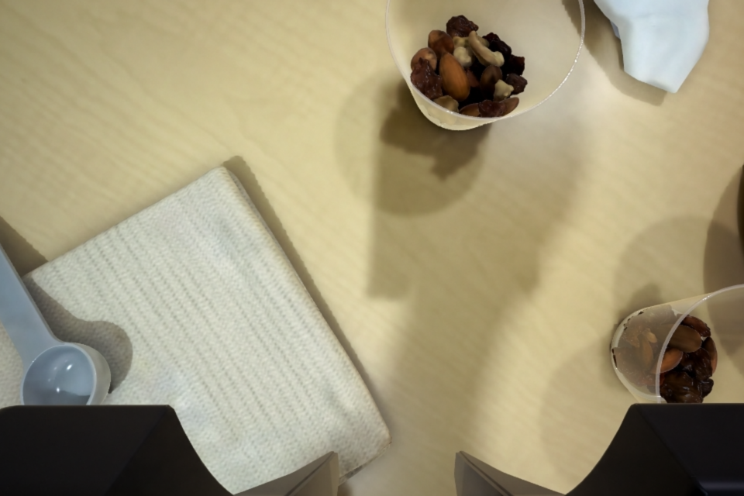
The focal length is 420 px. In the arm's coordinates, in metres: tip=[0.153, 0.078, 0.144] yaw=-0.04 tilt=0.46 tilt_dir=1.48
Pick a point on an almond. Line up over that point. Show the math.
Almond: at (454, 86)
Going straight down, the gripper lands at: (391, 379)
Offset right in the picture ≈ 0.034 m
Offset up in the picture ≈ 0.161 m
Picture right, in the arm's axes = (cos(yaw), sin(yaw)) = (cos(-0.04), sin(-0.04)) = (0.999, -0.040)
Picture up, in the arm's axes = (-sin(yaw), cos(yaw)) = (0.040, 0.999)
Move = offset right · picture right + offset up · picture up = 0.034 · (0.999, -0.040) + 0.161 · (0.040, 0.999) = (0.040, 0.159) m
New position = tip + move = (0.153, 0.078) + (0.040, 0.159) = (0.193, 0.237) m
Distance to move = √(0.040² + 0.159²) = 0.164 m
Lined up to begin with (within 0.02 m)? 0.164 ≥ 0.02, so no
